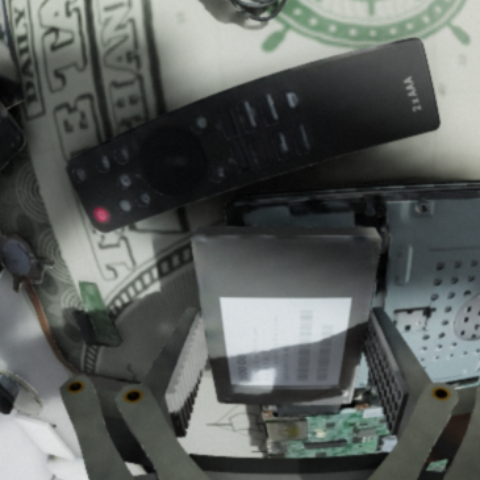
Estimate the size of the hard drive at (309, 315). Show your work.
Actual size ≈ 7.0 cm
Endpoints: (201, 315), (369, 315)
Apparent size = 369 - 201 = 168 px
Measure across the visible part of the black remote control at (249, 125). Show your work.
Actual size ≈ 4.2 cm
Endpoints: (237, 85), (266, 178)
Apparent size = √((266 - 237)² + (178 - 85)²) = 97 px
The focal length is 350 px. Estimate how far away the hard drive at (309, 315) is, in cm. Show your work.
Depth = focal length · actual size / apparent size = 350 · 7.0 / 168 = 14.6 cm
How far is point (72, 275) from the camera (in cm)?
19.7
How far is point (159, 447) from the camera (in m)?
0.072
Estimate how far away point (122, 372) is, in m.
0.236
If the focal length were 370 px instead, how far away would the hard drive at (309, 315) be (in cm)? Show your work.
Depth = focal length · actual size / apparent size = 370 · 7.0 / 168 = 15.4 cm
